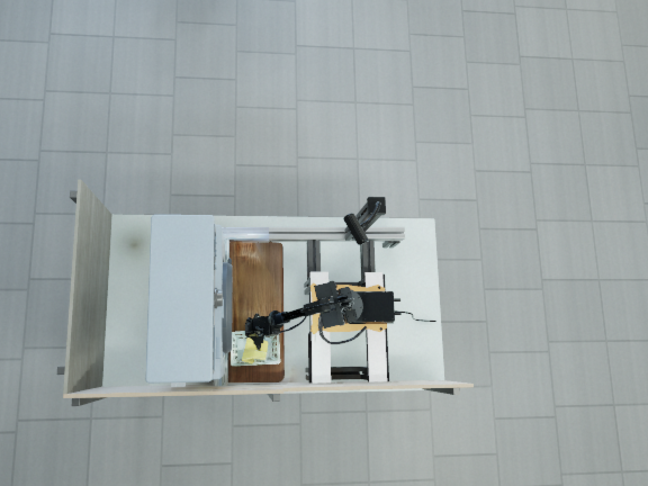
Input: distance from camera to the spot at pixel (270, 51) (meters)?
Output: 2.87
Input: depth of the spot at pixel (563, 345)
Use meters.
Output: 2.78
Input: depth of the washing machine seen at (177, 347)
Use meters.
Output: 1.22
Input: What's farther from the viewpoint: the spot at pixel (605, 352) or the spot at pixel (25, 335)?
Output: spot at pixel (605, 352)
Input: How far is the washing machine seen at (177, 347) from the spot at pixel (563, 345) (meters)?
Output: 2.18
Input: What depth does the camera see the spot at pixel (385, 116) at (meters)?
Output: 2.89
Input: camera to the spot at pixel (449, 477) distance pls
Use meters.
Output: 2.57
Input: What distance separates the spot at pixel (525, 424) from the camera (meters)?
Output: 2.67
